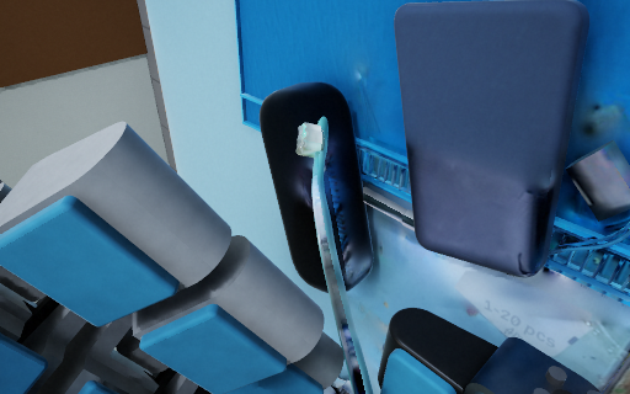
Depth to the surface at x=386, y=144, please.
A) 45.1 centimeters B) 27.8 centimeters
B
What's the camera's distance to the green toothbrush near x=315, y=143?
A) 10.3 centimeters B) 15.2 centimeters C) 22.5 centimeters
C
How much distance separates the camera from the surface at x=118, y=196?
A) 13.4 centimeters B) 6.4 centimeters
B
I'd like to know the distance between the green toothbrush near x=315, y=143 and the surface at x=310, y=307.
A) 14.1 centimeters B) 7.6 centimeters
A
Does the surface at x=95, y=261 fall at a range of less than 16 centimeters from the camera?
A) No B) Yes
B
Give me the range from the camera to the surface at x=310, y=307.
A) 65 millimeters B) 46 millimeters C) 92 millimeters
C
